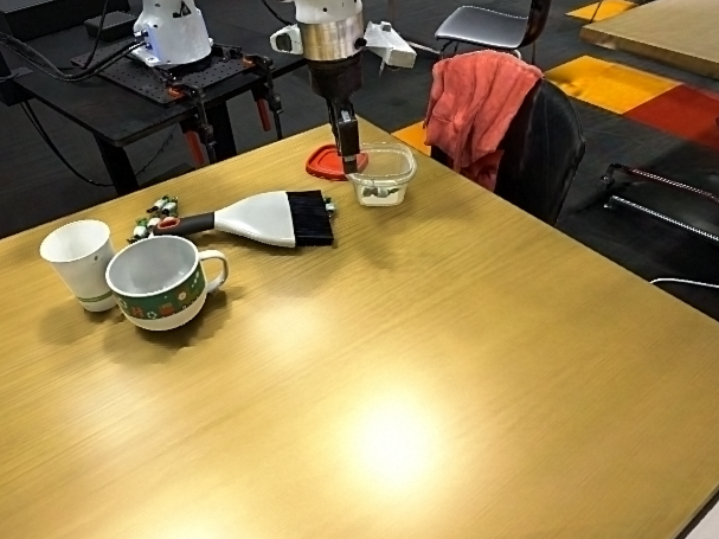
How much farther from the camera is the white brush near x=309, y=219 than the white cup near x=83, y=254? Give it in cm.
Answer: Something like 11.4 cm.
Report the depth value at the clear plastic lunchbox near x=384, y=185. Give it in cm.
Answer: It's 80.1 cm away.
What's farther from the viewpoint: the white green patterned mug near x=159, y=301 or the chair near x=492, y=25?
Answer: The chair is further away.
Work out whether point x=174, y=56 or point x=20, y=305 is the more distant one.
Answer: Point x=174, y=56, it's more distant.
Estimate depth: the pink red cloth near x=456, y=107. Give it in cm.
Answer: It's about 114.1 cm away.
how far is the white green patterned mug near x=159, y=301 from the pink red cloth near x=456, y=107 in real life
Give it in cm.
Answer: Close to 83.2 cm.
Where along the depth axis is point x=713, y=346, counting from the camera? Give it in cm.
Answer: 63.5 cm from the camera.
